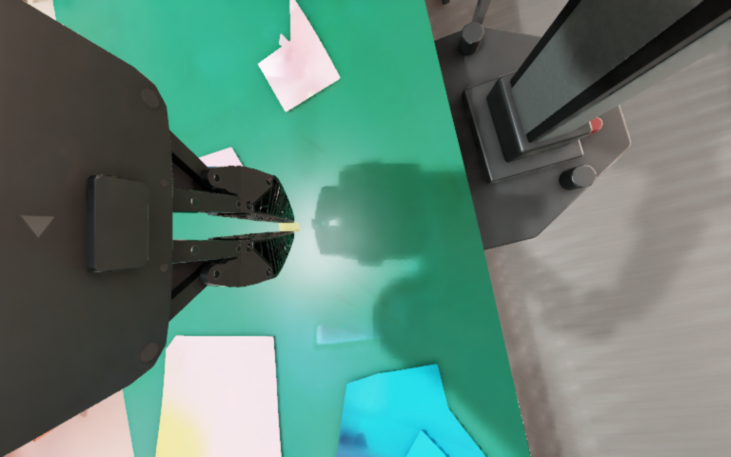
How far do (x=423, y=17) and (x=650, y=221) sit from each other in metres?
1.109

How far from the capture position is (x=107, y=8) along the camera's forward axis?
0.270 m

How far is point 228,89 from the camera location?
0.813 ft

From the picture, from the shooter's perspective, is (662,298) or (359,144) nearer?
(359,144)

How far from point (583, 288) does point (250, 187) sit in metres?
1.128

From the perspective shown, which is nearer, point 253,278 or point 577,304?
point 253,278

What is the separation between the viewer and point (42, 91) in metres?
0.045

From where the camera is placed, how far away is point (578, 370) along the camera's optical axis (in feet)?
2.823

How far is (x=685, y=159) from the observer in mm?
809

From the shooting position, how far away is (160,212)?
67 mm

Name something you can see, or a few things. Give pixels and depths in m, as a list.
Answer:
- blue paper sheet (375, 425): 0.223 m
- pink sheet (302, 61): 0.230 m

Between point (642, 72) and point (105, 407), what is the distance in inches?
28.83

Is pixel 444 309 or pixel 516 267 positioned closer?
pixel 444 309

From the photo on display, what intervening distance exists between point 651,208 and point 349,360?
1.165 meters

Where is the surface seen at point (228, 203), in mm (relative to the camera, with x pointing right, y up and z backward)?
(-63, 12, -112)

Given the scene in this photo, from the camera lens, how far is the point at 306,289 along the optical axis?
236 mm

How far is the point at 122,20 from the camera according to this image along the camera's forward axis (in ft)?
0.877

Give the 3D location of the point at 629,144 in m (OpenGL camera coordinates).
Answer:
(0.638, 0.203, -0.589)
